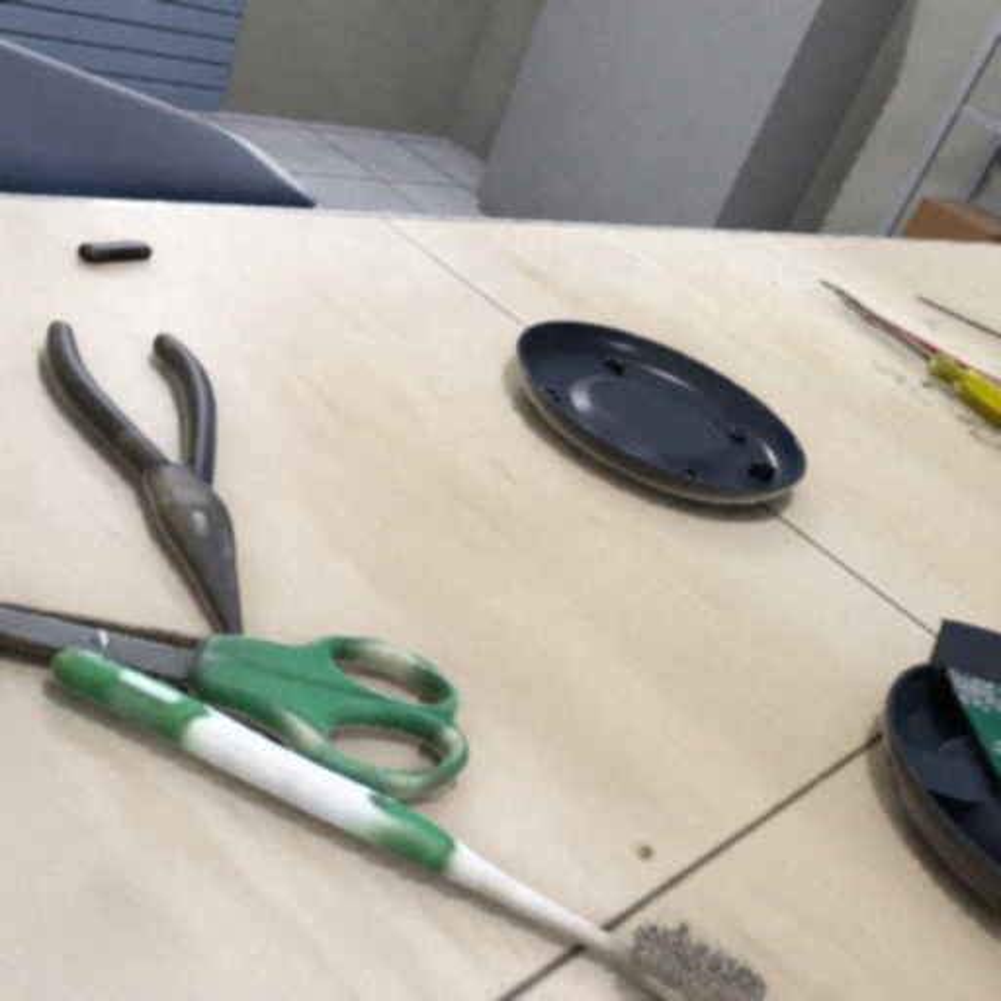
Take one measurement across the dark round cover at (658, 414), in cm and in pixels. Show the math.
Physical size ≈ 15.0 cm
Opposite edges: (516, 343), (797, 484)
Apparent size = √((797 − 516)² + (484 − 343)²) = 314 px
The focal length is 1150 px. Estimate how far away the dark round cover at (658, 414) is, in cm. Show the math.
Distance = focal length × physical size / apparent size = 1150 × 15.0 / 314 = 54.9 cm
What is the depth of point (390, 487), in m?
0.424
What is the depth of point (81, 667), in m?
0.282
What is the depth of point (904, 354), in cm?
83.7
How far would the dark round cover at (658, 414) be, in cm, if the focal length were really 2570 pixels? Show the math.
Distance = focal length × physical size / apparent size = 2570 × 15.0 / 314 = 122.8 cm
